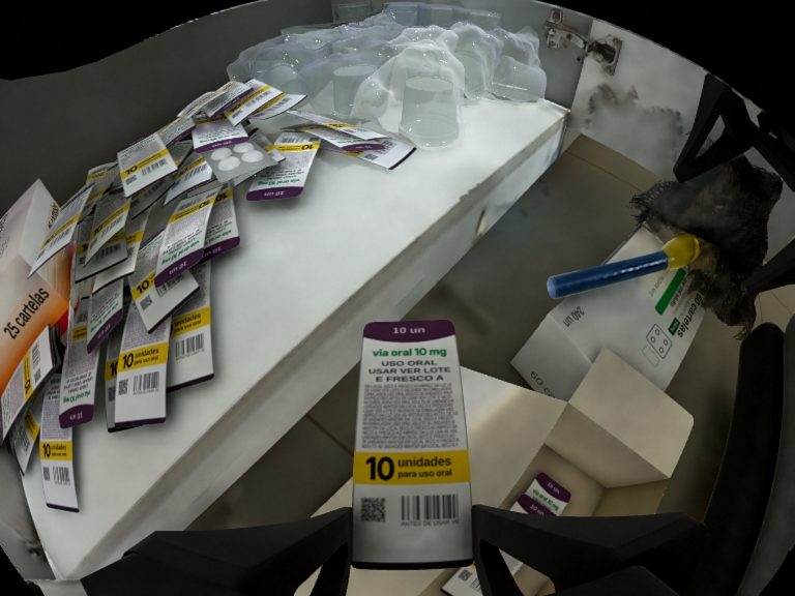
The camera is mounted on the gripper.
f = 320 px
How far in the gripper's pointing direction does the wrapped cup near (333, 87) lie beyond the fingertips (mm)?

92 millimetres

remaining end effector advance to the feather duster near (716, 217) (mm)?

66 millimetres

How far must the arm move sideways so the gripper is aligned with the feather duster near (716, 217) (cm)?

27.7 centimetres to the right

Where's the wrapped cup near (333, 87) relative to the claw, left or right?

left

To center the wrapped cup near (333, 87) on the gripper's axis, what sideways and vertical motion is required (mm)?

56 millimetres to the left; 262 millimetres up

